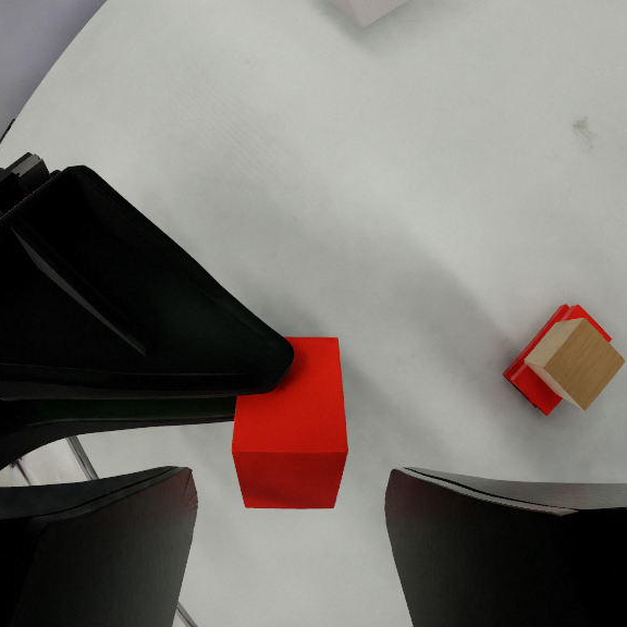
Which would be closer to the fingertips, the spot at 332,573 or the tan wood block located at 580,354?
a) the tan wood block located at 580,354 b) the spot at 332,573
a
lateral delta fingertips to the spot at 144,26
a) 0.142 metres to the left b) 0.142 metres to the right
a
Figure out if the end effector must move up or down in its own image frame to point at the spot at 144,26.
a) up b) down
a
how far in front of the tool tip is the spot at 144,26, along the approach
a) 0.716 metres b) 0.372 metres
b
